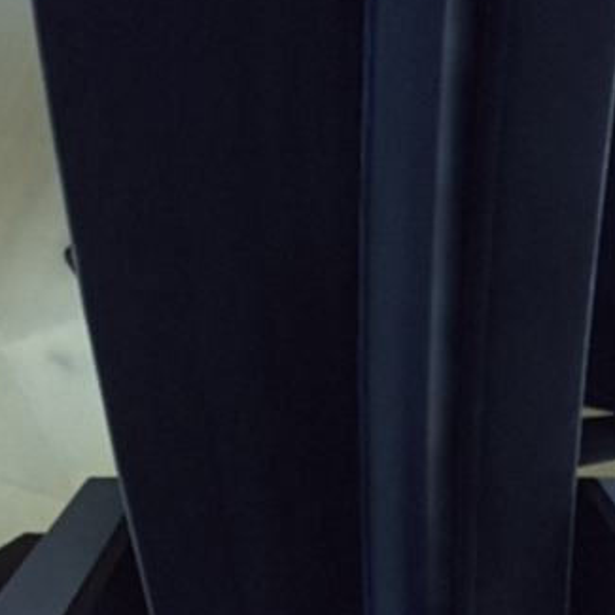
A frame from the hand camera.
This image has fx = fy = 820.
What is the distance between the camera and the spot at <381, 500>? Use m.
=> 0.053 m
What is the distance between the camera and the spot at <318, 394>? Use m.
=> 0.063 m
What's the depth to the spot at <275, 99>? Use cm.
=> 5.7 cm
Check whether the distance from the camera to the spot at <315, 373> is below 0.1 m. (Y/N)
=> Y
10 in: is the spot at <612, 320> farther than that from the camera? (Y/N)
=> Y
